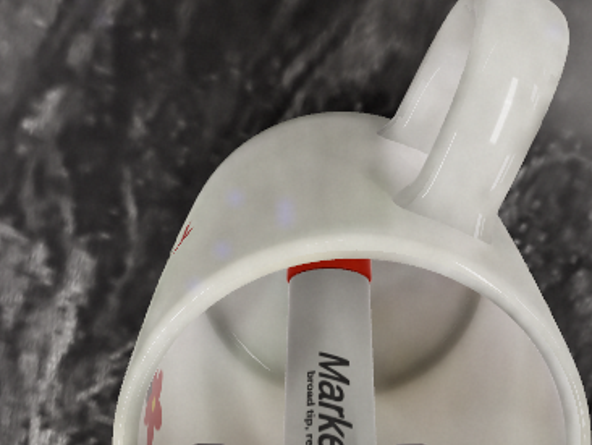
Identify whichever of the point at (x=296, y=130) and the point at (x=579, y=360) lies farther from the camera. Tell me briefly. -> It would be the point at (x=579, y=360).
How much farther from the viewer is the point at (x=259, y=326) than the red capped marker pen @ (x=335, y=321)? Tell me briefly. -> The point at (x=259, y=326) is farther by 6.5 cm.
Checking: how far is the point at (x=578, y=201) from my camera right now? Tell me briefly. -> The point at (x=578, y=201) sits about 22.2 cm away.
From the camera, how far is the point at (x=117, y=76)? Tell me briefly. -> It's about 21.6 cm away.
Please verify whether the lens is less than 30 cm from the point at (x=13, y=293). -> yep
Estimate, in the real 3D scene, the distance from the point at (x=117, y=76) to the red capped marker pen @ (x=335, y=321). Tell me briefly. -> Approximately 10.5 cm.
